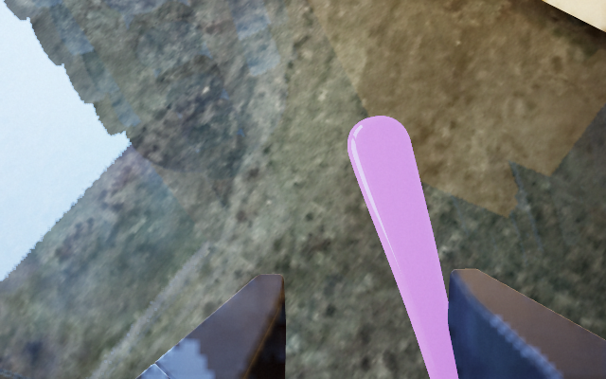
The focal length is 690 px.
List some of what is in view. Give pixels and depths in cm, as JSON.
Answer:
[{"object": "purple knife", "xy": [379, 182], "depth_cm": 24.0}]

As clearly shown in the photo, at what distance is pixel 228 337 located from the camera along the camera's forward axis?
8.3 centimetres

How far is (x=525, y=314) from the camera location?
0.088 metres

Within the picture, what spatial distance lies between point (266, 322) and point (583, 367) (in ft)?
0.123

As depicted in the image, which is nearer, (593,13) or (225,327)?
(225,327)

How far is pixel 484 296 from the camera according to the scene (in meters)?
0.095

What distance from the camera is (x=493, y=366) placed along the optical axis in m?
0.088

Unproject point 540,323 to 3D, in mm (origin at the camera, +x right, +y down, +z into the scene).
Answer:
(29, 16, 85)

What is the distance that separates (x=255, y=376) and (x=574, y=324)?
1.54 inches

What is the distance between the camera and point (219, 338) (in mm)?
83

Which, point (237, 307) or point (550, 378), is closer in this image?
point (550, 378)

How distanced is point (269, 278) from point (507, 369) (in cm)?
3.8

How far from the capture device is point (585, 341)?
7.9 cm

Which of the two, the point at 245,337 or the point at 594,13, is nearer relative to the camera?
the point at 245,337

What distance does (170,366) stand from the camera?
76mm

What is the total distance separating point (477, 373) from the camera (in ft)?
0.308

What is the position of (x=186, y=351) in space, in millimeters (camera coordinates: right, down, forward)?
(-14, 19, 80)
